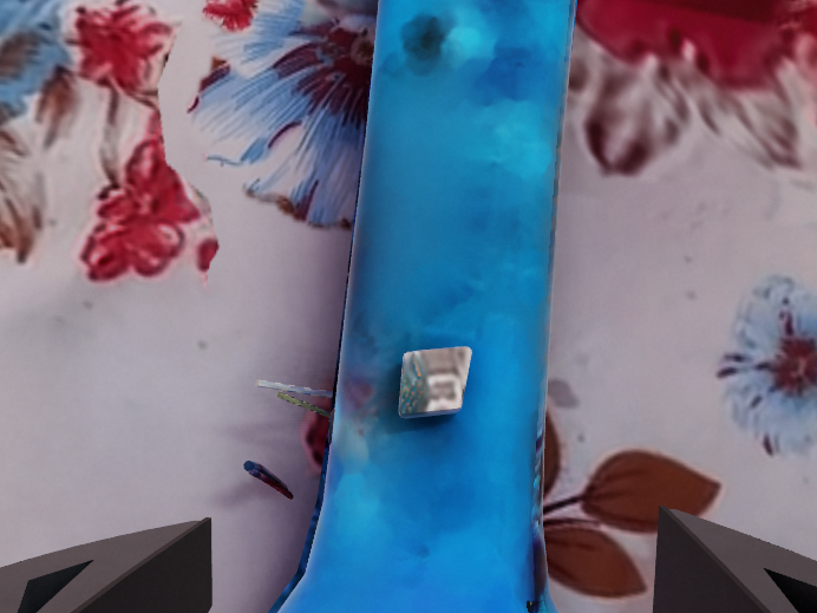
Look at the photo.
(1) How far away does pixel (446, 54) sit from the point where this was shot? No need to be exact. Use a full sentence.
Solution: Along the camera's viewing axis, pixel (446, 54) is 0.19 m out.
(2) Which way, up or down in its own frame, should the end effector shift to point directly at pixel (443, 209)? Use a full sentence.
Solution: In the gripper's own frame, the vertical direction toward pixel (443, 209) is up.
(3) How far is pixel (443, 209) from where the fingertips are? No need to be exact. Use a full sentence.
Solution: The distance from the fingertips to pixel (443, 209) is 0.07 m.
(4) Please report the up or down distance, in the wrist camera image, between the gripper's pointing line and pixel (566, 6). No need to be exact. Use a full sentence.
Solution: In the wrist camera image, the vertical offset of pixel (566, 6) from the gripper's pointing line is 0.06 m up.
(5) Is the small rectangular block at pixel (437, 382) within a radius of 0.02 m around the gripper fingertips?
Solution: no
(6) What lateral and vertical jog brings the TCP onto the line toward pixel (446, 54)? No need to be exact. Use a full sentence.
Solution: Aiming the tool tip at pixel (446, 54) without moving forward requires 0.00 m right and 0.05 m up.
